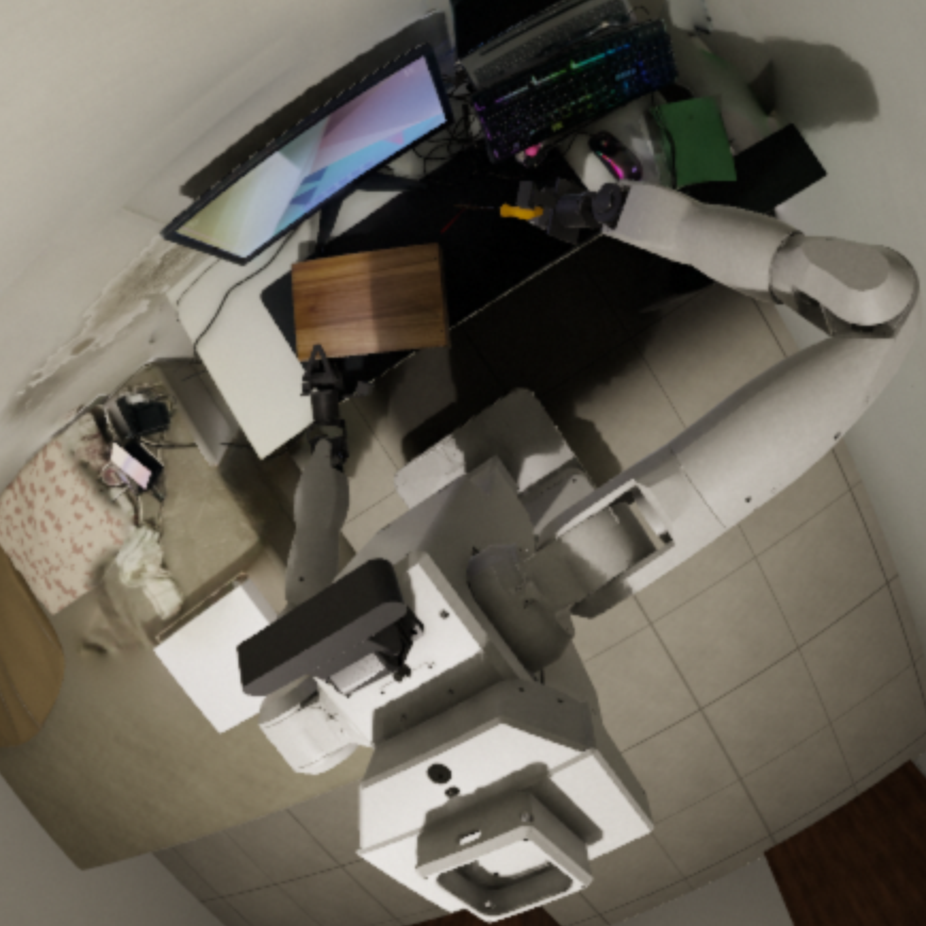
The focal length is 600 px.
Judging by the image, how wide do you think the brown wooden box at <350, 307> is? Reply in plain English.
The width of the brown wooden box at <350, 307> is 20.5 cm.
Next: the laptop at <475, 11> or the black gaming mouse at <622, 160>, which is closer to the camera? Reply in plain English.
For the laptop at <475, 11> versus the black gaming mouse at <622, 160>, closer to the camera is the laptop.
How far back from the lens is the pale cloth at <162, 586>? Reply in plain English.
The camera is separated from the pale cloth at <162, 586> by 162.1 cm.
